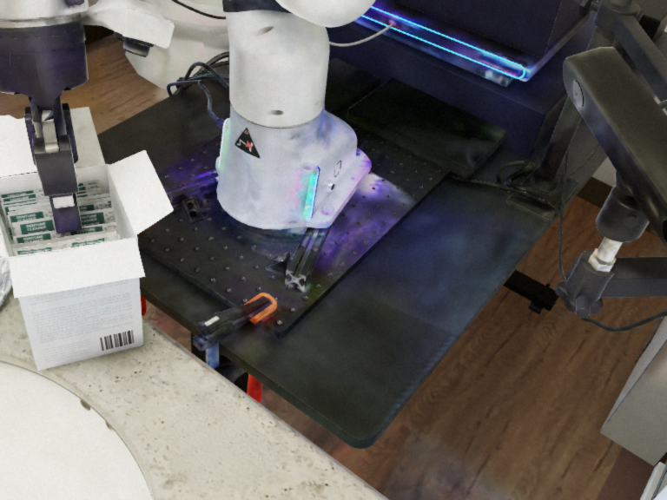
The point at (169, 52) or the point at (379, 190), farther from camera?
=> the point at (169, 52)
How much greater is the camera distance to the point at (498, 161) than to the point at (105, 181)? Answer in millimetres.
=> approx. 443 mm
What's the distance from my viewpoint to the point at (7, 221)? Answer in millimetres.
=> approx. 652 mm
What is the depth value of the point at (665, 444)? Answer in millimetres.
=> approx. 1618 mm
